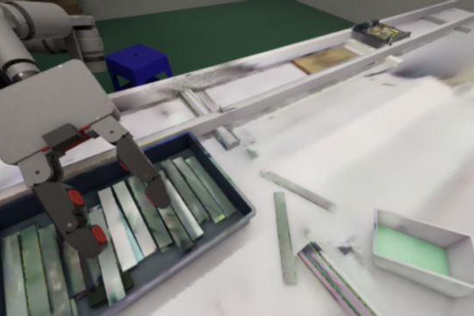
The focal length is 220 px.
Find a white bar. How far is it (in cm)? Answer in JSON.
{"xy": [115, 226], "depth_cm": 43.7}
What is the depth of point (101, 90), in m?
0.387
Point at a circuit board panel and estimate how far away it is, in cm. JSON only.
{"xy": [384, 32], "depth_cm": 108.6}
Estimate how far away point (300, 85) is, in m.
0.747
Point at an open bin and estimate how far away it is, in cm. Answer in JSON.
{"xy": [422, 258], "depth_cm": 44.6}
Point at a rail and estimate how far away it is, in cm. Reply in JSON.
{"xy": [257, 105], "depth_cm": 67.4}
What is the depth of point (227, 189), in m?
0.495
